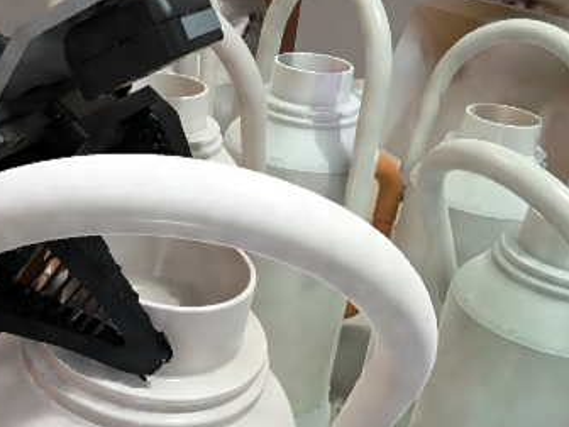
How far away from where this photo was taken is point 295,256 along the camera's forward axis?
209mm

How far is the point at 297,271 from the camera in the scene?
0.743m

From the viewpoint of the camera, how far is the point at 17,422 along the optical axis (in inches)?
10.92

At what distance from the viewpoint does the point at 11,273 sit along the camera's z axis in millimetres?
262

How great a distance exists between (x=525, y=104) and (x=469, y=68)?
0.169m

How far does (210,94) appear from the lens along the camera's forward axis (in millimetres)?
794

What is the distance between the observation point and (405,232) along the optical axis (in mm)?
828

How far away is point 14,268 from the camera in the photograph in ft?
0.855

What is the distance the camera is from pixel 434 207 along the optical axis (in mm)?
616

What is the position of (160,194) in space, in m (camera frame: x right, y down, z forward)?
(-0.031, -0.005, 0.196)

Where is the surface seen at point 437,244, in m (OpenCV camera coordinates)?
(0.120, 0.027, 0.646)

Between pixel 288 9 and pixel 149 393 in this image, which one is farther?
pixel 288 9

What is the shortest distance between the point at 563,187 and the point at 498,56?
1.151m

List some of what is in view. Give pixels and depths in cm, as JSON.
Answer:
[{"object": "thermos shell", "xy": [554, 338], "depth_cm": 55.7}]

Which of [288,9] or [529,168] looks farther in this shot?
[288,9]

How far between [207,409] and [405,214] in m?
0.571

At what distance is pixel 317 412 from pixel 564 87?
0.858 m

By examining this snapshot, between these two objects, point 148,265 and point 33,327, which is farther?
point 148,265
